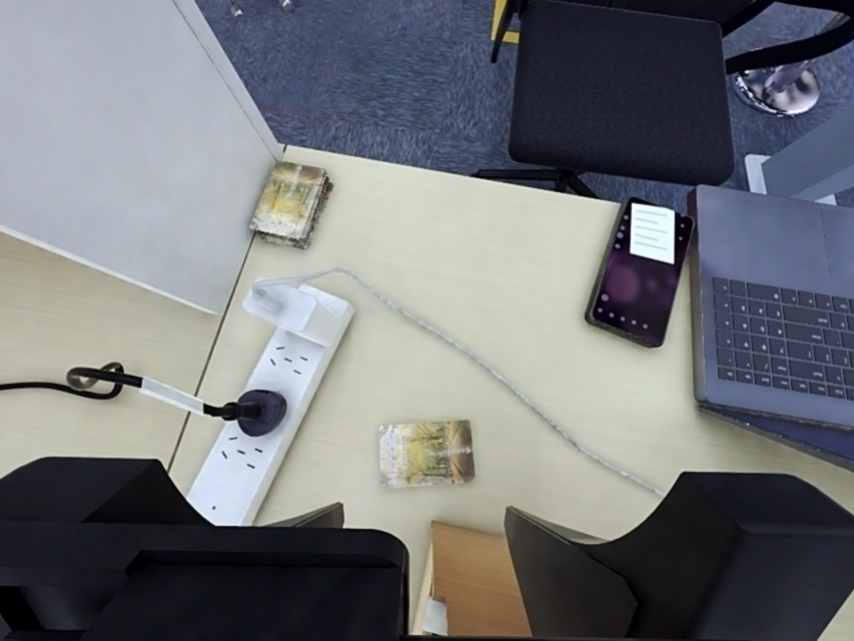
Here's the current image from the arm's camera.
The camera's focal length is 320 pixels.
how wide would u say the black phone near (644,230) is
(1) 8.0 cm
(2) 3.7 cm

(1)

Give me the longest visible dimension of the card near (399,454).
(1) 38.7 cm
(2) 8.6 cm
(3) 18.2 cm
(4) 82.1 cm

(2)

